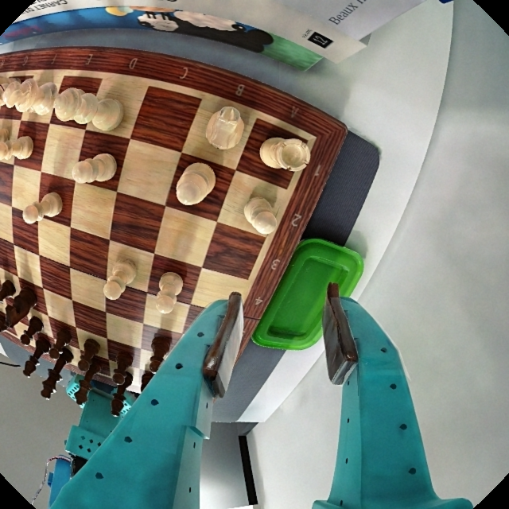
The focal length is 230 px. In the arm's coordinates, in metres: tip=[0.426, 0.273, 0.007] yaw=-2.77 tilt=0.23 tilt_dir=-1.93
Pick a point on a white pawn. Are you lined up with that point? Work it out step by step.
White pawn: at (266, 219)
Spot straight below the gripper: (258, 227)
Error right in the picture ≈ 0.000 m
Error up in the picture ≈ 0.014 m
Picture right, in the arm's axes = (cos(yaw), sin(yaw)) = (cos(-2.77), sin(-2.77)) = (-0.932, -0.363)
Picture up, in the arm's axes = (-sin(yaw), cos(yaw)) = (0.363, -0.932)
Move = error right × picture right + error up × picture up = 0.000 × (-0.932, -0.363) + 0.014 × (0.363, -0.932) = (0.005, -0.013) m
Target = tip + move = (0.426, 0.273) + (0.005, -0.013) = (0.431, 0.260) m
Length of the move = √(0.005² + (-0.013)²) = 0.014 m
Lined up (within 0.02 m)? 0.014 < 0.02, so yes
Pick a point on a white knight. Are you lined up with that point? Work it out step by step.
White knight: at (228, 129)
Spot straight below the gripper: (258, 227)
Error right in the picture ≈ -0.015 m
Error up in the picture ≈ 0.053 m
Picture right, in the arm's axes = (cos(yaw), sin(yaw)) = (cos(-2.77), sin(-2.77)) = (-0.932, -0.363)
Picture up, in the arm's axes = (-sin(yaw), cos(yaw)) = (0.363, -0.932)
Move = error right × picture right + error up × picture up = -0.015 × (-0.932, -0.363) + 0.053 × (0.363, -0.932) = (0.033, -0.044) m
Target = tip + move = (0.426, 0.273) + (0.033, -0.044) = (0.459, 0.229) m
Length of the move = √(0.033² + (-0.044)²) = 0.055 m
Lined up (within 0.02 m)? 0.055 ≥ 0.02, so no
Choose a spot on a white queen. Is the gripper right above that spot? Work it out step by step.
White queen: at (106, 109)
Spot straight below the gripper: (258, 227)
Error right in the picture ≈ -0.074 m
Error up in the picture ≈ 0.074 m
Picture right, in the arm's axes = (cos(yaw), sin(yaw)) = (cos(-2.77), sin(-2.77)) = (-0.932, -0.363)
Picture up, in the arm's axes = (-sin(yaw), cos(yaw)) = (0.363, -0.932)
Move = error right × picture right + error up × picture up = -0.074 × (-0.932, -0.363) + 0.074 × (0.363, -0.932) = (0.096, -0.042) m
Target = tip + move = (0.426, 0.273) + (0.096, -0.042) = (0.522, 0.231) m
Length of the move = √(0.096² + (-0.042)²) = 0.105 m
Lined up (within 0.02 m)? 0.105 ≥ 0.02, so no
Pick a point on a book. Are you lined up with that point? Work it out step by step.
Book: at (260, 40)
Spot straight below the gripper: (258, 227)
Error right in the picture ≈ 0.005 m
Error up in the picture ≈ 0.113 m
Picture right, in the arm's axes = (cos(yaw), sin(yaw)) = (cos(-2.77), sin(-2.77)) = (-0.932, -0.363)
Picture up, in the arm's axes = (-sin(yaw), cos(yaw)) = (0.363, -0.932)
Move = error right × picture right + error up × picture up = 0.005 × (-0.932, -0.363) + 0.113 × (0.363, -0.932) = (0.036, -0.107) m
Target = tip + move = (0.426, 0.273) + (0.036, -0.107) = (0.462, 0.166) m
Length of the move = √(0.036² + (-0.107)²) = 0.113 m
Lined up (within 0.02 m)? 0.113 ≥ 0.02, so no
